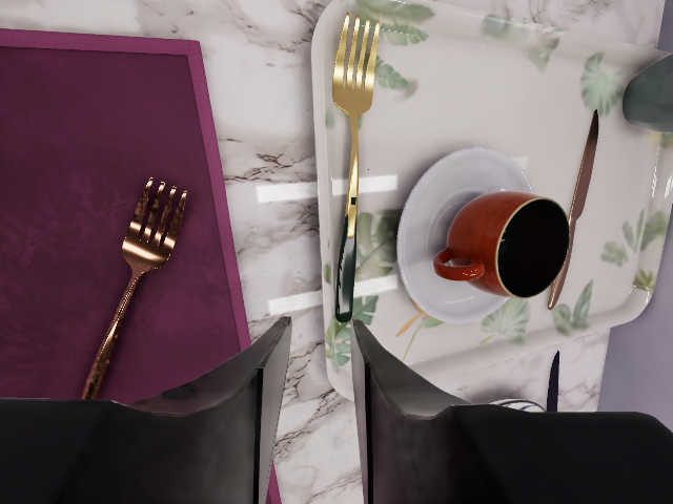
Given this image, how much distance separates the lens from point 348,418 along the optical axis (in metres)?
0.272

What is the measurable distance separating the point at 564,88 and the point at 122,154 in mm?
376

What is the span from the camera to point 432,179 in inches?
9.00

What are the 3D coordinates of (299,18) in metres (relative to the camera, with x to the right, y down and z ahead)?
(-0.025, -0.156, 0.194)

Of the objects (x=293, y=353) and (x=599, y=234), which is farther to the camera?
(x=599, y=234)

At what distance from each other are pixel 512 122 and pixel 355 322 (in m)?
0.253

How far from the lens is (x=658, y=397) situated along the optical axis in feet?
1.283

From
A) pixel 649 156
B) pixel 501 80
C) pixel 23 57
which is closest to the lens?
pixel 23 57

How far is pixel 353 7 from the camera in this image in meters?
0.190

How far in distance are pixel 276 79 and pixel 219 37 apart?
0.129 feet

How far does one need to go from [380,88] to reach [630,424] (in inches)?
9.21

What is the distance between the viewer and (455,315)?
0.857 feet

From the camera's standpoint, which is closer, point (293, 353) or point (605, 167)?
point (293, 353)

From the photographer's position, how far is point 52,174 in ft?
0.537

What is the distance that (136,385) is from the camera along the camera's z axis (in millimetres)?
200

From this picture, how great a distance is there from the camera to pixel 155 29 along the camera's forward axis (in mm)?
169

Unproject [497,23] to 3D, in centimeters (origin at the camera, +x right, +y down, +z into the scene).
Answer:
(12.5, -17.7, 22.6)
